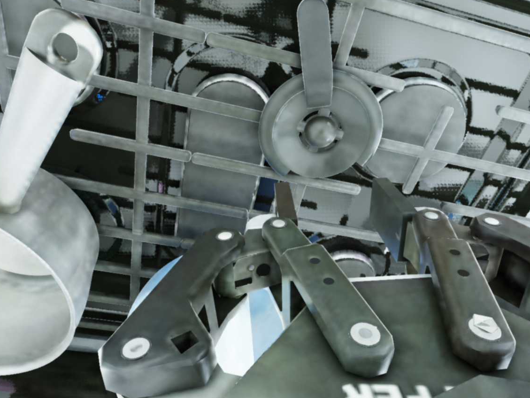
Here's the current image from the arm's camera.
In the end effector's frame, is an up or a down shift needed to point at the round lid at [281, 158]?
down

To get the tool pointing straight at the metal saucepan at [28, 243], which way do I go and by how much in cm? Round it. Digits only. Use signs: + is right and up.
-19, -6

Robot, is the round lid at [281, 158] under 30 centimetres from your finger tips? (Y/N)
Y

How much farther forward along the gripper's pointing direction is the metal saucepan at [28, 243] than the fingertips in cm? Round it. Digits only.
7

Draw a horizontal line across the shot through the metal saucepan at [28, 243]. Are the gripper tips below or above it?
above

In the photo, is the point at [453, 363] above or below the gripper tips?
below

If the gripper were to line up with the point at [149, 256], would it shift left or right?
left

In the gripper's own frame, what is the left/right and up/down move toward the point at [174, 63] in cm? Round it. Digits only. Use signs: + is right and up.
-11, 5

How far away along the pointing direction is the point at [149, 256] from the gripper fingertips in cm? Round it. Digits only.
24

